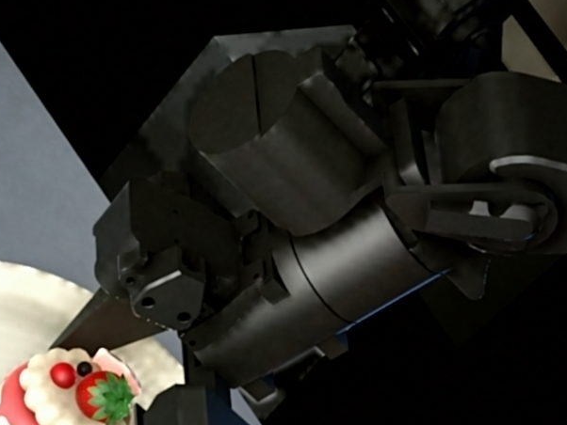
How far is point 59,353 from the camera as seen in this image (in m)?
1.27

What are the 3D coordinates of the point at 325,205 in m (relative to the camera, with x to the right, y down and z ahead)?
(0.018, -0.003, 1.156)

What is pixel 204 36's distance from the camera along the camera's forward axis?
10.291 ft

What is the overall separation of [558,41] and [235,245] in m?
0.69

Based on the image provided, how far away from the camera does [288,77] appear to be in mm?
1143

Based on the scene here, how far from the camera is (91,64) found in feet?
9.71

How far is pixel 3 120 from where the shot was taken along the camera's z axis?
1.46m

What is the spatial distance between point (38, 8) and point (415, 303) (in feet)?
3.69

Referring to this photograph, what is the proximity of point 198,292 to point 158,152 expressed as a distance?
0.53 m

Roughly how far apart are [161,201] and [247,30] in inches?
79.15

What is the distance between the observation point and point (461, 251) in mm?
1198

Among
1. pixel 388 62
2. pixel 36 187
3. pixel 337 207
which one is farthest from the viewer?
pixel 388 62

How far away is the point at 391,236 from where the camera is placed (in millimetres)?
1177

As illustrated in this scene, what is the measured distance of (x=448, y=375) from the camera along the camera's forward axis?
1.94 meters

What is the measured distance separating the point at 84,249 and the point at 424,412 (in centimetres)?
60.9

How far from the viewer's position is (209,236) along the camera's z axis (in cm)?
120.5

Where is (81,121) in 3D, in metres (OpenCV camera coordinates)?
(-0.214, -0.096, 2.875)

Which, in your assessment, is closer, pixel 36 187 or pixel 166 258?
pixel 166 258

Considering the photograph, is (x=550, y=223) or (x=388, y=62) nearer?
(x=550, y=223)

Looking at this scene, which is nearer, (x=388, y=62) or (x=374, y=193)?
(x=374, y=193)

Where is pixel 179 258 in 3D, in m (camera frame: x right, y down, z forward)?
(-0.044, 0.020, 1.163)

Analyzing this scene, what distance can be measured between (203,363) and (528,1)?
71.8 centimetres

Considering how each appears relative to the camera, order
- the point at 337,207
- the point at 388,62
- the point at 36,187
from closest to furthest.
the point at 337,207
the point at 36,187
the point at 388,62
